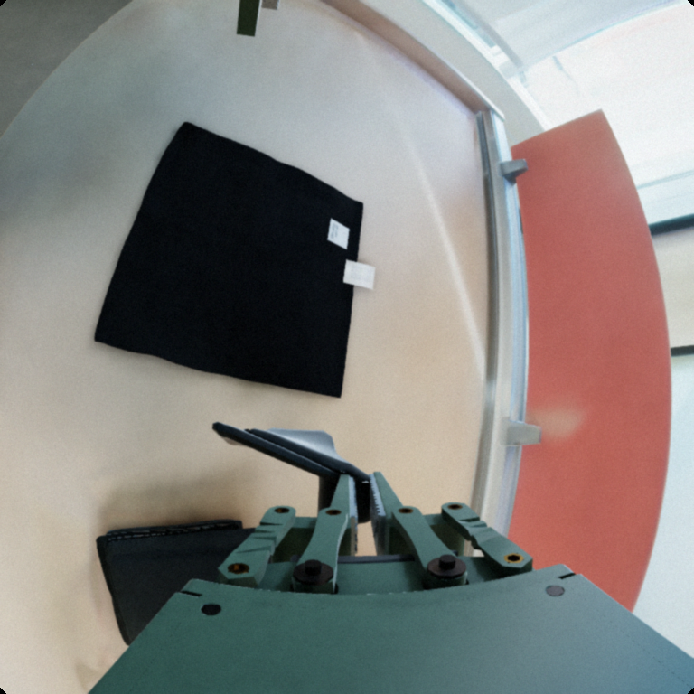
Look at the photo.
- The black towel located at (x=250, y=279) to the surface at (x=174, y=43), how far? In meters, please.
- 0.45 meters
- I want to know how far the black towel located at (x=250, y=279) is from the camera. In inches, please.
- 16 inches
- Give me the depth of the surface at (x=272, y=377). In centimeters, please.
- 40 centimeters
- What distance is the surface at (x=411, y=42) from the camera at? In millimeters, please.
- 633 millimeters
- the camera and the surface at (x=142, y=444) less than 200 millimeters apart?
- no
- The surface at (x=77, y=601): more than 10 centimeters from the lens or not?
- yes
